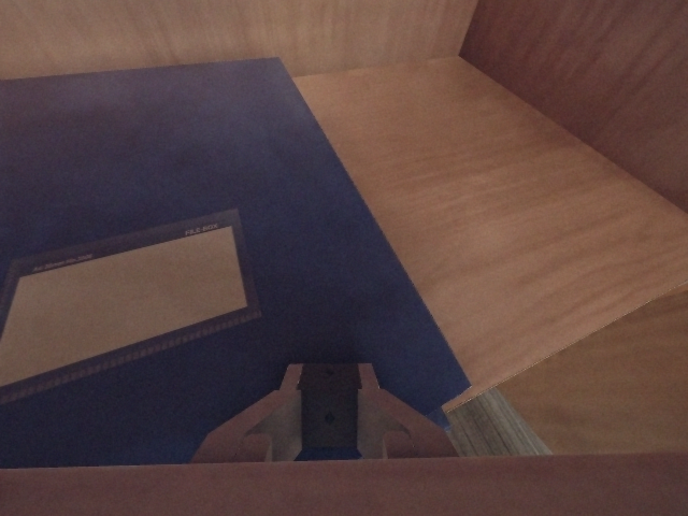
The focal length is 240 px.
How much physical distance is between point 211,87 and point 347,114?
5.08 inches

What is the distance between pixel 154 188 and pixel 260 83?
0.446 feet

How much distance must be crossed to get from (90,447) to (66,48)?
32.3cm

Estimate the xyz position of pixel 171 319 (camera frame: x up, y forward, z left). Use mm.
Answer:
(-25, 98, 71)

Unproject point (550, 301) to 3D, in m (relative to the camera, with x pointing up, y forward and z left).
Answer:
(-0.028, 0.154, -0.134)

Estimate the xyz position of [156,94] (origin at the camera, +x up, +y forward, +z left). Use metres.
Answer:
(0.128, 0.187, 0.147)

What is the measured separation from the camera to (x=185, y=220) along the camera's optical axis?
124 millimetres

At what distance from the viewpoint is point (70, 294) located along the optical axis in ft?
0.33

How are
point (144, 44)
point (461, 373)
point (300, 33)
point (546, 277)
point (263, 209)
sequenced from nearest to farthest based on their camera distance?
1. point (461, 373)
2. point (263, 209)
3. point (546, 277)
4. point (144, 44)
5. point (300, 33)

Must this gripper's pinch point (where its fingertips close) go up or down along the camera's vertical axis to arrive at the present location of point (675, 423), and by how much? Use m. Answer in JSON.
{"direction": "down", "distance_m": 0.138}

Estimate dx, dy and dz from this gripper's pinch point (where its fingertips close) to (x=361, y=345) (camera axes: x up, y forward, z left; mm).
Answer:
(9, 9, -12)

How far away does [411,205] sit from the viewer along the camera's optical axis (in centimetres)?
19.2

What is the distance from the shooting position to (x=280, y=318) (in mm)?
101

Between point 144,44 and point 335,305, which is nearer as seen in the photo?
point 335,305

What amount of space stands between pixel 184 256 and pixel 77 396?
2.36 inches

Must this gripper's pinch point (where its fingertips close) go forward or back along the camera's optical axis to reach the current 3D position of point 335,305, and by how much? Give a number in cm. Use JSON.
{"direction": "forward", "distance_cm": 1.7}

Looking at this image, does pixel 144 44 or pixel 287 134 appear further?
pixel 144 44

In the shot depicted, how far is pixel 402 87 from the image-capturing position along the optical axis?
293 mm

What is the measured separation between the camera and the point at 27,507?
2.9 centimetres

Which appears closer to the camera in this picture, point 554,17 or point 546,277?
point 546,277

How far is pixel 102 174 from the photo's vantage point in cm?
13.8

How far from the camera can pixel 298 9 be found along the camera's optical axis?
24.6 centimetres

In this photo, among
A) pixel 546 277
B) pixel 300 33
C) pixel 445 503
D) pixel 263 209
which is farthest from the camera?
pixel 300 33

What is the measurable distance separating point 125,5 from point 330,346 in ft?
1.07

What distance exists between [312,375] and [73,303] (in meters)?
0.11

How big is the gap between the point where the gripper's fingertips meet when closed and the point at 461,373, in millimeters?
51

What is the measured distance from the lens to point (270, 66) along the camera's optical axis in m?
0.22
